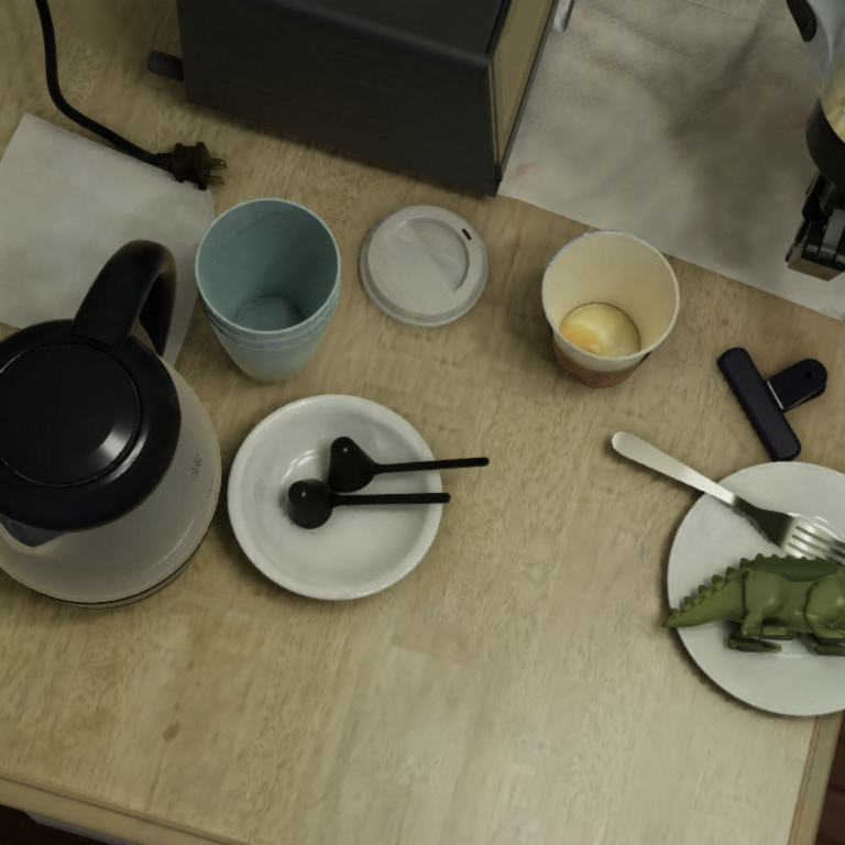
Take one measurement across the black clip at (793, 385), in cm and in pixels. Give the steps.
Physical size ≈ 6.3 cm
Endpoints: (744, 413), (825, 368)
Apparent size = √((825 - 744)² + (413 - 368)²) = 93 px
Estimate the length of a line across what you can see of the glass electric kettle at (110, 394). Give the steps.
Physical size ≈ 22.3 cm
Endpoints: (110, 257), (110, 607)
Apparent size = 607 - 257 = 350 px
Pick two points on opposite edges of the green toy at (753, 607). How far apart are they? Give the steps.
Physical size ≈ 6.4 cm
Endpoints: (752, 652), (756, 555)
Apparent size = √((756 - 752)² + (652 - 555)²) = 97 px
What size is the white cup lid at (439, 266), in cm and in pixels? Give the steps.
Physical size ≈ 8.9 cm
Endpoints: (360, 266), (487, 266)
Apparent size = 487 - 360 = 127 px
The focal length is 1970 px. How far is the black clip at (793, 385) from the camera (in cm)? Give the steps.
Distance from the camera = focal length · physical size / apparent size = 1970 · 6.3 / 93 = 133.5 cm
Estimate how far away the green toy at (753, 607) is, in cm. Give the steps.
Distance from the camera = focal length · physical size / apparent size = 1970 · 6.4 / 97 = 130.0 cm
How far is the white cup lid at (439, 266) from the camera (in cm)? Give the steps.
Distance from the camera = focal length · physical size / apparent size = 1970 · 8.9 / 127 = 138.1 cm
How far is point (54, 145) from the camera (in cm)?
139.3
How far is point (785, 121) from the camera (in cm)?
143.1
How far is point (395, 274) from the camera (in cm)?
136.6
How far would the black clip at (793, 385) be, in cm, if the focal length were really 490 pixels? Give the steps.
Distance from the camera = focal length · physical size / apparent size = 490 · 6.3 / 93 = 33.2 cm
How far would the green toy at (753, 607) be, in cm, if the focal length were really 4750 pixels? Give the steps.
Distance from the camera = focal length · physical size / apparent size = 4750 · 6.4 / 97 = 313.4 cm
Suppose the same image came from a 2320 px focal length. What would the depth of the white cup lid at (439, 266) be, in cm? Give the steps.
Distance from the camera = focal length · physical size / apparent size = 2320 · 8.9 / 127 = 162.6 cm
